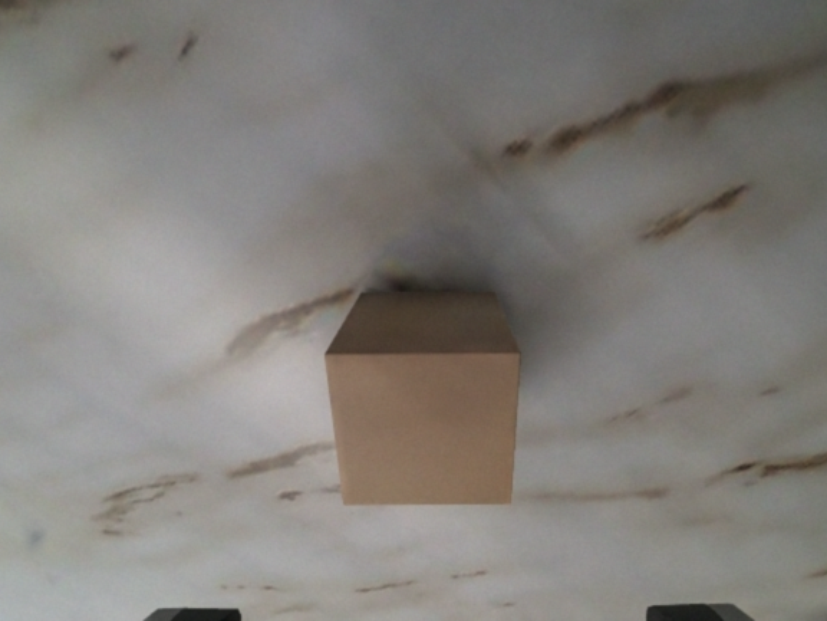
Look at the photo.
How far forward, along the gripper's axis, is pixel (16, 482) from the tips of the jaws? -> around 13.4 centimeters
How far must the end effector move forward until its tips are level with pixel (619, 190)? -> around 6.1 centimeters
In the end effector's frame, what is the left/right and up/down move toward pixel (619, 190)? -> right 7.3 centimeters; up 12.5 centimeters
